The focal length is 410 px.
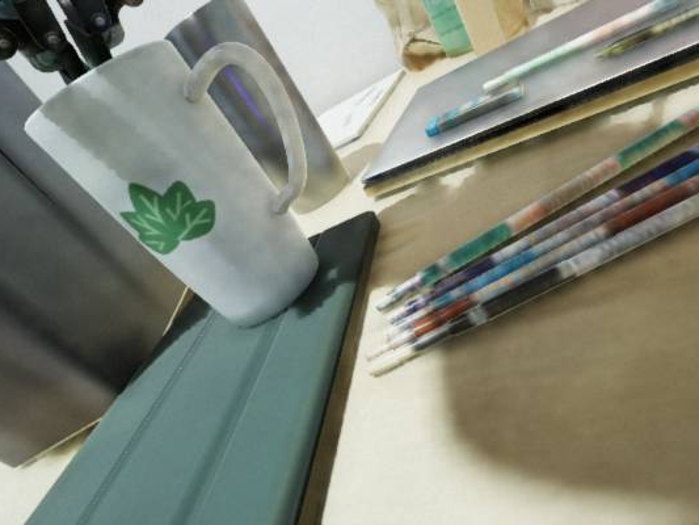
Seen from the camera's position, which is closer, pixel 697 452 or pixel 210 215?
pixel 697 452

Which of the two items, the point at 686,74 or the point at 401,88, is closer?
the point at 686,74

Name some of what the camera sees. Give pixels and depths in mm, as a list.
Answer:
- blue pencil [592, 222]: 168 mm
- white mug [244, 256]: 232 mm
- black-white pen [697, 204]: 146 mm
- small rectangular block [499, 95]: 288 mm
- teal-white pencil [437, 273]: 206 mm

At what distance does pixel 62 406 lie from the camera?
29.3 centimetres

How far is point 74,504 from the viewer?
21.7cm

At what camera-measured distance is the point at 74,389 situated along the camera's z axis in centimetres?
28.7

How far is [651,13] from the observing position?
0.27 metres

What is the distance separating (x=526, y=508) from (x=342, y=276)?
15.8cm

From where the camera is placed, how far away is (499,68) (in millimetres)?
370

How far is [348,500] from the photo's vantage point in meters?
0.14

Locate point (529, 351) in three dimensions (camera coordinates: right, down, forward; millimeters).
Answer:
(66, 33, 147)

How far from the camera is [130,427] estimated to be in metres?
0.25

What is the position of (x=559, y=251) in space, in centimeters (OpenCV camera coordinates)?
(8.8, -0.5, 16.6)

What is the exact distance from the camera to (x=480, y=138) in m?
0.28

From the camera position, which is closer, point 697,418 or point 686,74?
point 697,418

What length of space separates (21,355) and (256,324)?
5.87 inches

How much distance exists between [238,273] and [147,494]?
111mm
